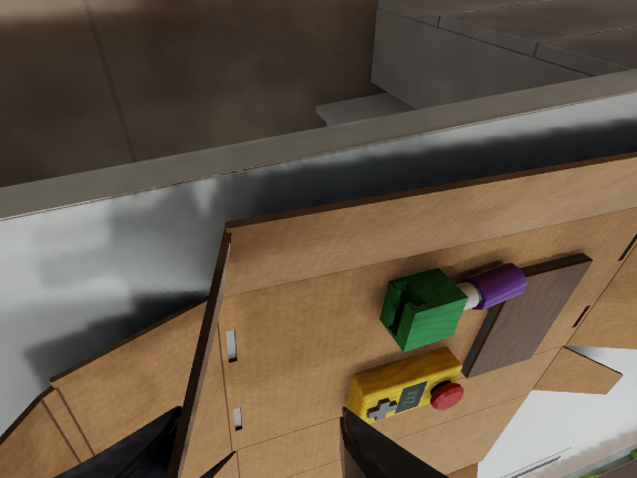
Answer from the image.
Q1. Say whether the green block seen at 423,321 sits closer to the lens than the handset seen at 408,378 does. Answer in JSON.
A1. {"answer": true}

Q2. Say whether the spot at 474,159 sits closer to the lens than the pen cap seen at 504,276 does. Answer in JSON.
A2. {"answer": true}

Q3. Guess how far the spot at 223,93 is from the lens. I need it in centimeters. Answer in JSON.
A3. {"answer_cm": 86.4}

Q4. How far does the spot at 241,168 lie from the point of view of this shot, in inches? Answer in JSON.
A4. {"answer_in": 5.9}

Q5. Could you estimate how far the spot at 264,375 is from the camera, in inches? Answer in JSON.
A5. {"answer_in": 8.9}

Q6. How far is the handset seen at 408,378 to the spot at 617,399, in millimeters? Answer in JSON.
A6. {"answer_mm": 446}

